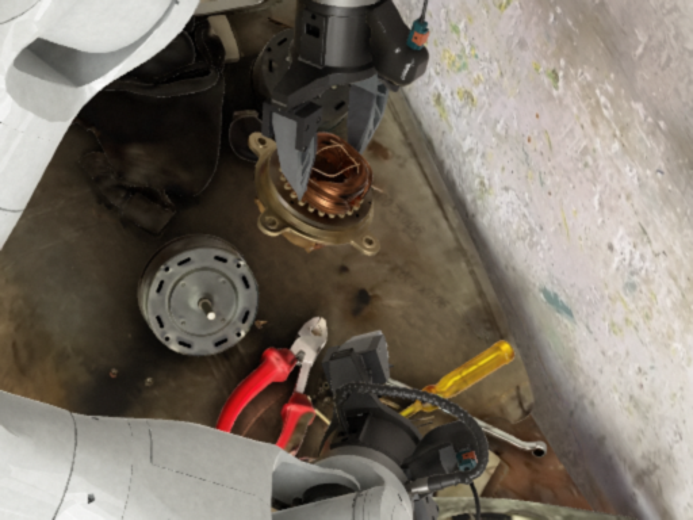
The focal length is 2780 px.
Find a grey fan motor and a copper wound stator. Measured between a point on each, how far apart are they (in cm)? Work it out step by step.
Grey fan motor: at (184, 280), depth ≈ 219.6 cm
Copper wound stator: at (330, 182), depth ≈ 220.0 cm
Gap in the image plane ≈ 14.0 cm
Depth gap = 220.0 − 219.6 = 0.4 cm
Total distance = √(gap in the image plane² + depth gap²) = √(14.0² + 0.4²) = 14.0 cm
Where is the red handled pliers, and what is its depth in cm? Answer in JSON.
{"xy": [276, 360], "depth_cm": 223.1}
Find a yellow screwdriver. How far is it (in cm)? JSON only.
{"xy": [497, 352], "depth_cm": 227.7}
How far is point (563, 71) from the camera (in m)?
2.223
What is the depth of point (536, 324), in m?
2.363
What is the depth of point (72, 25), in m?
1.496
